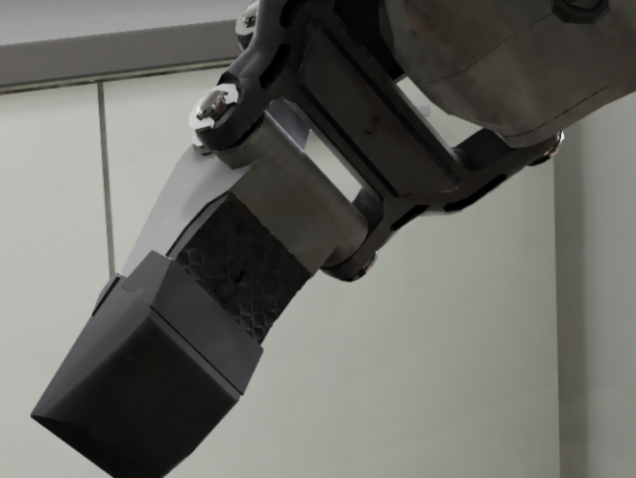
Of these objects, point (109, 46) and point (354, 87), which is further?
point (109, 46)

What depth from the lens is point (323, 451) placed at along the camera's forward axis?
2054 mm

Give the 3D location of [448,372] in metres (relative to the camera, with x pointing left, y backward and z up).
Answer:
(-0.115, -2.114, -0.118)

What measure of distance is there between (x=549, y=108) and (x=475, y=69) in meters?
0.014

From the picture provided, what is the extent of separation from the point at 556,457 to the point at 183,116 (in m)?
0.517

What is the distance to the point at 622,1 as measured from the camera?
338mm

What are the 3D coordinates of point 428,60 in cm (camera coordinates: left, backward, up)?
(-1.6, -34.7, 2.6)

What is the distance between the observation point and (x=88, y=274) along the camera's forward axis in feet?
6.252

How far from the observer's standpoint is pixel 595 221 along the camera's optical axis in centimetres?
219.0

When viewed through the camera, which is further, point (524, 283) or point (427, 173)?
point (524, 283)

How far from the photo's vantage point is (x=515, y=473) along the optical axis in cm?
217.3

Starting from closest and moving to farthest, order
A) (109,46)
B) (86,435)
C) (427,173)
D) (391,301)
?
(86,435), (427,173), (109,46), (391,301)

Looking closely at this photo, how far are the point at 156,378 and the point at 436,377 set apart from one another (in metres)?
1.776

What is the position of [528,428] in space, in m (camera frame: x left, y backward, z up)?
(-0.192, -2.173, -0.172)

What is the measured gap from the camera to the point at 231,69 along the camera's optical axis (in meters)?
0.348

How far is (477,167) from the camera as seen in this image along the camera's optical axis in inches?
14.31

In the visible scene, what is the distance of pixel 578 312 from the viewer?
7.318 feet

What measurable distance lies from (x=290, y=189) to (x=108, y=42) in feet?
5.000

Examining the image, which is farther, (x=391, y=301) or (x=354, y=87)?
(x=391, y=301)

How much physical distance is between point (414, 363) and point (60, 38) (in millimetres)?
460

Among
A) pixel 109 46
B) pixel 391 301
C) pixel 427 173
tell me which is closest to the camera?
pixel 427 173

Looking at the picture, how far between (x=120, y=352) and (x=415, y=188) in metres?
0.054

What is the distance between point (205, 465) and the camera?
1.991m
